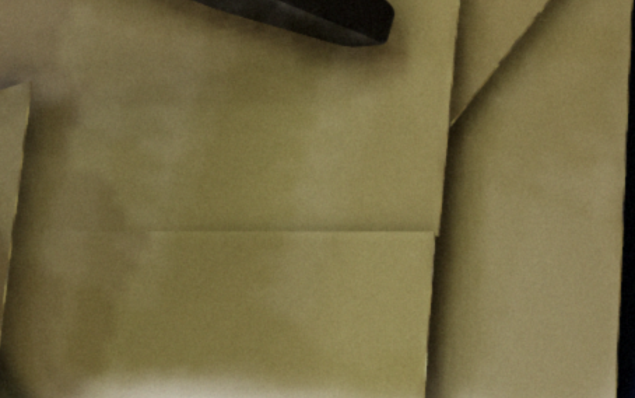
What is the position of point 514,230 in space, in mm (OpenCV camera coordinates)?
(21, 3, 434)

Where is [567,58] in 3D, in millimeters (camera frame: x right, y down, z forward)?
(27, -15, 436)

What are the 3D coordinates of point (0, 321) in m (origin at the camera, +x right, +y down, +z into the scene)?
(-0.034, 0.013, 0.445)

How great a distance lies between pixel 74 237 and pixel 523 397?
54mm

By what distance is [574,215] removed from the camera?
0.432 metres

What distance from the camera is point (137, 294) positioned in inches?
17.42

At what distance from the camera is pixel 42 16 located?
455mm

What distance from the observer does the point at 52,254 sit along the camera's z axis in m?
0.447

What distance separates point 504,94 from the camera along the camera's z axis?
0.439 metres

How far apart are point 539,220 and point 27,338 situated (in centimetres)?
5.8

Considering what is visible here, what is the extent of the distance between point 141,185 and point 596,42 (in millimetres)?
52

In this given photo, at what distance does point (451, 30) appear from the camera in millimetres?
437

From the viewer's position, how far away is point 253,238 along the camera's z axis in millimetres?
439

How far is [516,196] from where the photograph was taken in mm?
435

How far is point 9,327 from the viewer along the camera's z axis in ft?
1.468
